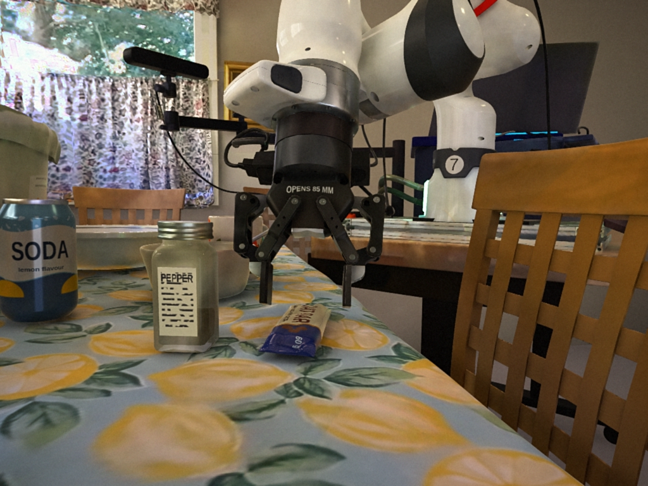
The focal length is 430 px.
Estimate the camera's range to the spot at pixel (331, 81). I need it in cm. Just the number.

39.1

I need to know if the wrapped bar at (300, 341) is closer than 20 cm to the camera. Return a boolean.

False

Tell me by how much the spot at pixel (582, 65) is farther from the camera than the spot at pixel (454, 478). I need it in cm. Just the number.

86.7

